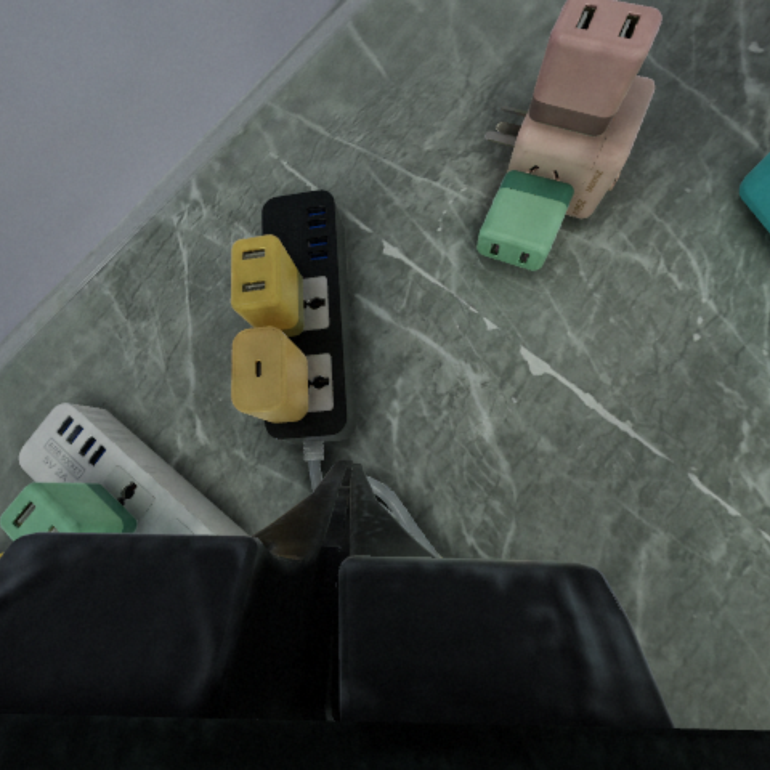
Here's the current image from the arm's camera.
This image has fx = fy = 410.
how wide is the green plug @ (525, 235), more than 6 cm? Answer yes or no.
No.
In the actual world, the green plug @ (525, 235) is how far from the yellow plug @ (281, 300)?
Close to 14.3 cm.
